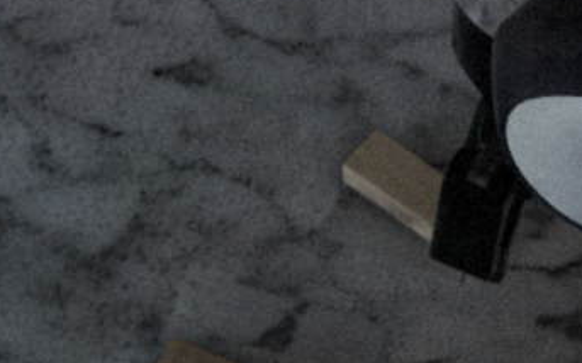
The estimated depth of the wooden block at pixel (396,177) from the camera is 4 ft.
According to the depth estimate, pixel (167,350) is 4 ft from the camera.
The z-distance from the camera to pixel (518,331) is 4 ft.
